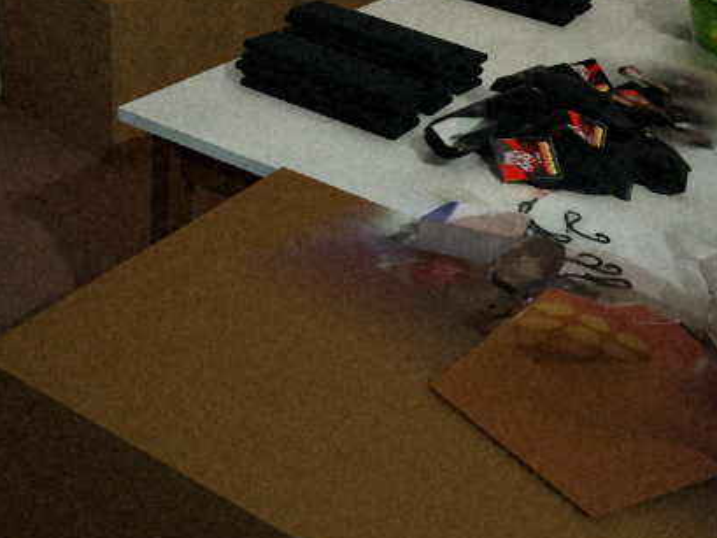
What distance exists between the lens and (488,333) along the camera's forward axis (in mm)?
818

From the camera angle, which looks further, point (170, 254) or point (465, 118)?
point (465, 118)

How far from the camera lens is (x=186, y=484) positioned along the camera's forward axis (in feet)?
2.048

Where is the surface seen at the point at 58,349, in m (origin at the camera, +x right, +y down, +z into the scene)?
(-0.252, 0.068, 0.714)

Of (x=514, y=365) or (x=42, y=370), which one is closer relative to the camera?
(x=42, y=370)

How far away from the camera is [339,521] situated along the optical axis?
0.606m

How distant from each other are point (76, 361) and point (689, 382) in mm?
541

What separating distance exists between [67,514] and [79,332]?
15.8cm

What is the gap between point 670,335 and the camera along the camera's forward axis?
2.794 ft

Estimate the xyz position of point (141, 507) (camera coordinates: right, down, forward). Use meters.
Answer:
(-0.171, 0.187, 0.669)

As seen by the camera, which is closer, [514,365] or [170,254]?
[514,365]

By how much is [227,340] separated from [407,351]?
16.2 centimetres

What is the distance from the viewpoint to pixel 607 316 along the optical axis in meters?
0.862

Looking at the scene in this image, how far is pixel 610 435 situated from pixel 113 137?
62.64 inches

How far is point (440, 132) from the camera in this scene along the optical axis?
1093mm

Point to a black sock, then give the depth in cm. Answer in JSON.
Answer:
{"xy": [525, 118], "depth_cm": 113.3}

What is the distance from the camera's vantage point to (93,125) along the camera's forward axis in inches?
80.85

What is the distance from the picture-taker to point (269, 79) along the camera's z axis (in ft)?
3.989
